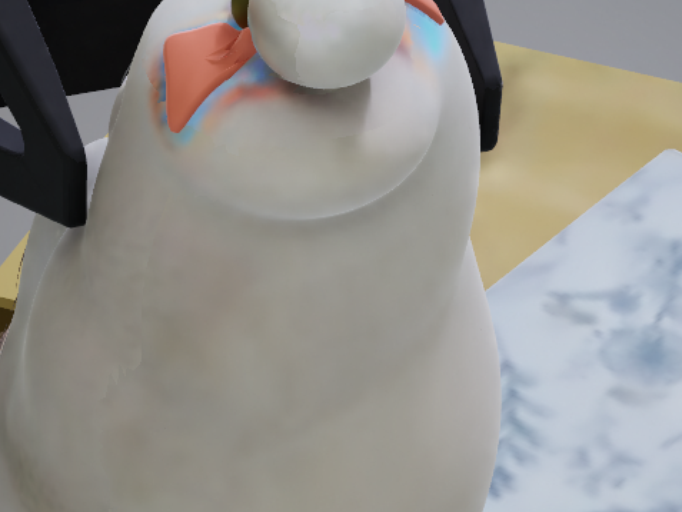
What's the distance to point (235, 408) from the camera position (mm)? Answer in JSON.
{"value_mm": 559}
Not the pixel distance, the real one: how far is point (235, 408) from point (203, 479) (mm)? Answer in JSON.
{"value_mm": 16}
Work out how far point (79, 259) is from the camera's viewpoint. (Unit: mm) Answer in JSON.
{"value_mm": 556}
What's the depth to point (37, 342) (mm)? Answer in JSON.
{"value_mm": 565}
